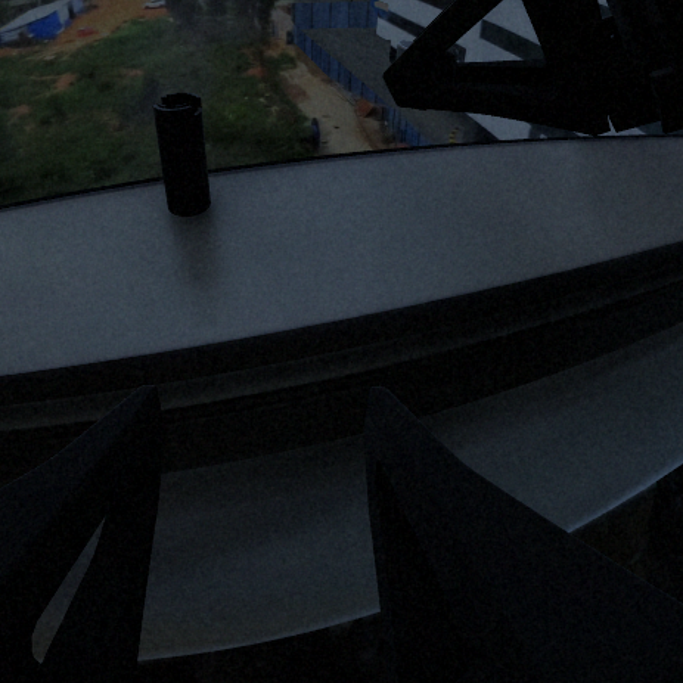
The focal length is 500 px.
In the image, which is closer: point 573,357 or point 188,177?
point 188,177

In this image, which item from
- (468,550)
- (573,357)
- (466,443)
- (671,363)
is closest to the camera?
(468,550)

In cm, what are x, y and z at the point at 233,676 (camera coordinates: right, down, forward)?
(-20.6, 74.7, 92.5)

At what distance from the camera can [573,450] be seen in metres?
0.574

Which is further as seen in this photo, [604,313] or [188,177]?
[604,313]

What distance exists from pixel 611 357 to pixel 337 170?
29.8cm

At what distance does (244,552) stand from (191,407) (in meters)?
0.319

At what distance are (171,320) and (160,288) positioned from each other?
0.022 meters

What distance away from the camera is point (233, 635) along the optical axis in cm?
82.7

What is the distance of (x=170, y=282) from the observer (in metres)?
0.211

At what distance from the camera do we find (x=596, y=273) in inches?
9.84

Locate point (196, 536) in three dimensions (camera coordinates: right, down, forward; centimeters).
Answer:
(-11.7, 16.9, 39.4)

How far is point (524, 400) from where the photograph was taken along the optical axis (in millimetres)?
394

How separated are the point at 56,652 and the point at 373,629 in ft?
3.757

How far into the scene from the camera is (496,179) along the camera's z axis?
293mm

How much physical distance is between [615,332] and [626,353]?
0.413ft

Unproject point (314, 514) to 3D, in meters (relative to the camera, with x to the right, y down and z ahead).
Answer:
(-0.020, 0.152, 0.425)

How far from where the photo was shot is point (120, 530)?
3.19 inches

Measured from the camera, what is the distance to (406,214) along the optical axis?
0.849ft

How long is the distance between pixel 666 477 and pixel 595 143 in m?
1.381

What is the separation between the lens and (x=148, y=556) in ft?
0.283

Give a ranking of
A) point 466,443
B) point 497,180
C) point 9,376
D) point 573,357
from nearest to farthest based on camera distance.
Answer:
point 9,376, point 497,180, point 573,357, point 466,443

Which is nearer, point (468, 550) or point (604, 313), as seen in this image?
point (468, 550)
